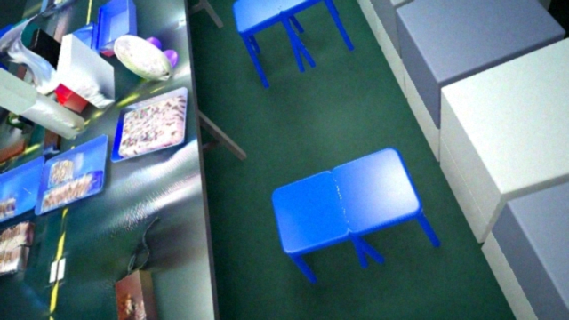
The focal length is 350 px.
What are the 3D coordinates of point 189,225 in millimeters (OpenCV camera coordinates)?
(-322, 222, 1188)

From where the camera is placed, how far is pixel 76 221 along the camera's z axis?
1.401 m

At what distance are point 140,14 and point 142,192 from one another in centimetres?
108.3

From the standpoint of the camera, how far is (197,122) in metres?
1.403

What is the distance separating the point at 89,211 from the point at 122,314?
0.507 meters

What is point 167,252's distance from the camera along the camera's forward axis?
1.175 metres

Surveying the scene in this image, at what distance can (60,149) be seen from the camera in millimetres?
1640

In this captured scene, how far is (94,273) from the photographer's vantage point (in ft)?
4.120

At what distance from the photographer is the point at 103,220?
1.349 meters

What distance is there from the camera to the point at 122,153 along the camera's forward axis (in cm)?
143.0

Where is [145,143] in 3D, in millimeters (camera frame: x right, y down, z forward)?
(-555, -66, 1392)

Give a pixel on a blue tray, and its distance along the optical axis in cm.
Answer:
(98, 155), 151.7 cm

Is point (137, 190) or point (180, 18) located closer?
point (137, 190)

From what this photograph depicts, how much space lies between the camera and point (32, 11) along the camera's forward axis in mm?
2430

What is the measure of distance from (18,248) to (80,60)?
0.823 m

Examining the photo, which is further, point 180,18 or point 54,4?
point 54,4

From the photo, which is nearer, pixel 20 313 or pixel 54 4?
pixel 20 313

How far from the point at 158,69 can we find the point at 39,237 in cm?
85.2
